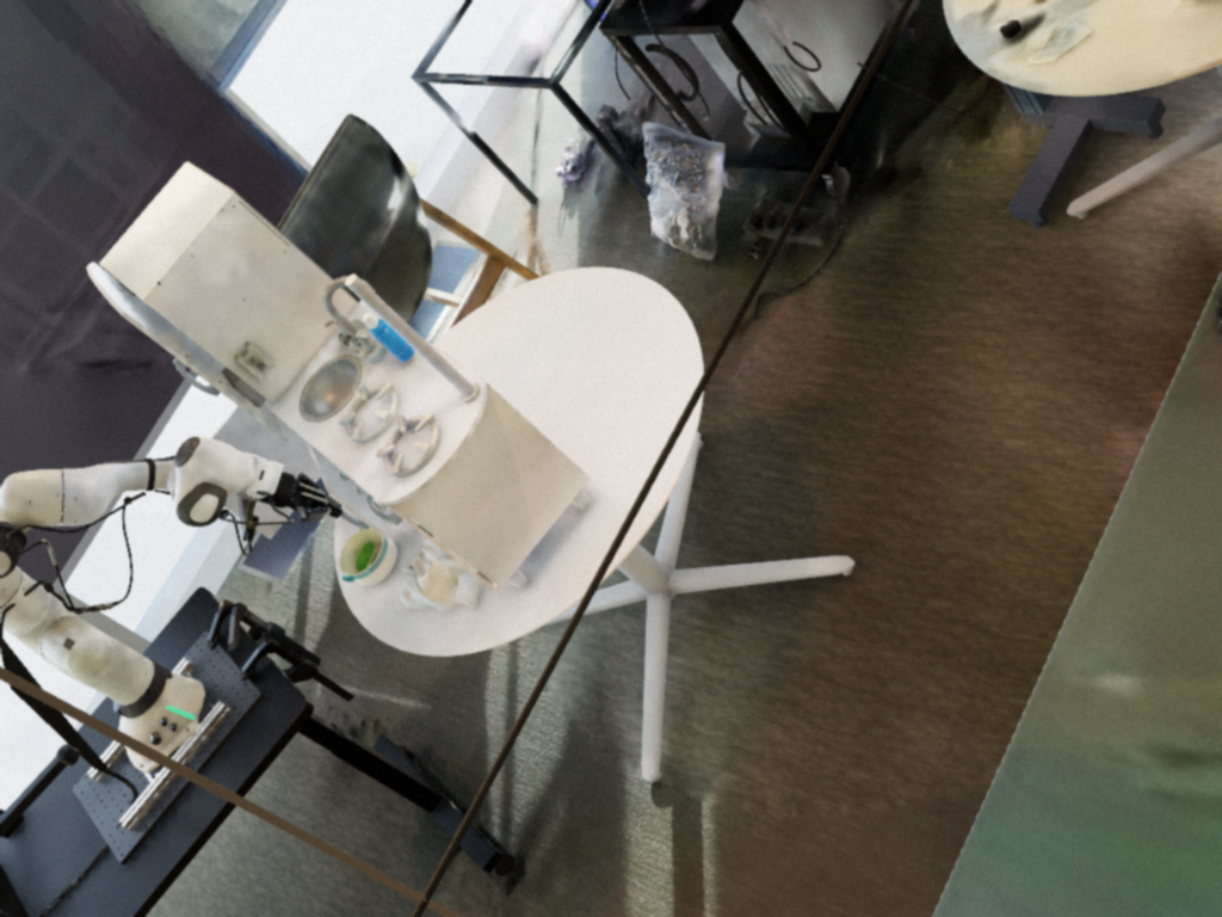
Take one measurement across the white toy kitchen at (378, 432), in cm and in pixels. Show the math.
True size ≈ 104.8 cm
Opposite edges: (127, 230), (529, 553)
Size in pixels = √((529 - 127)² + (553 - 230)²) = 516 px
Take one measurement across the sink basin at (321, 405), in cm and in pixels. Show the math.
True size ≈ 16.5 cm
Opposite edges: (302, 417), (359, 360)
Size in pixels = √((359 - 302)² + (417 - 360)²) = 81 px
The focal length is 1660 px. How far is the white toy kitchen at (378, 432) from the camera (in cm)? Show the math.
Depth = focal length · true size / size in pixels = 1660 · 104.8 / 516 = 337.1 cm
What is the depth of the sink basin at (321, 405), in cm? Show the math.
Depth = focal length · true size / size in pixels = 1660 · 16.5 / 81 = 338.1 cm
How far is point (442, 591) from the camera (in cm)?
351.8
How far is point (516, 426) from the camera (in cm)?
323.3
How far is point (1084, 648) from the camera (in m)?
2.917
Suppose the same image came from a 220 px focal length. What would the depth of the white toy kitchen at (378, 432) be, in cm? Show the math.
Depth = focal length · true size / size in pixels = 220 · 104.8 / 516 = 44.7 cm
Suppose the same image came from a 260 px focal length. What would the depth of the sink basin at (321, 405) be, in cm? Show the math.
Depth = focal length · true size / size in pixels = 260 · 16.5 / 81 = 53.0 cm
